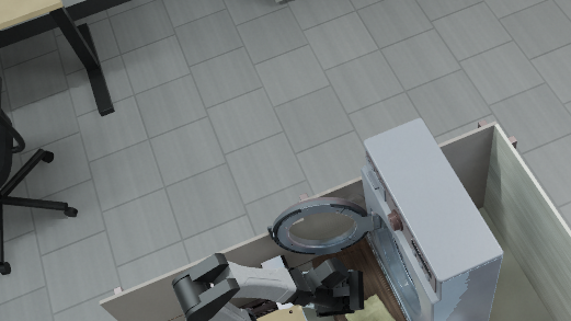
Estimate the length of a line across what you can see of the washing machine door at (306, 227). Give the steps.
Physical span ≈ 25.3 cm
Edges: (269, 233), (371, 218)
Span in the image = √((371 − 269)² + (233 − 218)²) = 103 px
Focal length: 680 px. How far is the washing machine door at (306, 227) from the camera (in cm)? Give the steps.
Depth = focal length × physical span / span in the image = 680 × 25.3 / 103 = 167.0 cm
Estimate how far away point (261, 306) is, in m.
1.945
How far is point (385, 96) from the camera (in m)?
3.257
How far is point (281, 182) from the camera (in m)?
3.079
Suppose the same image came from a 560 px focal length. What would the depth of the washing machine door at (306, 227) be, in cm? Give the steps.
Depth = focal length × physical span / span in the image = 560 × 25.3 / 103 = 137.6 cm
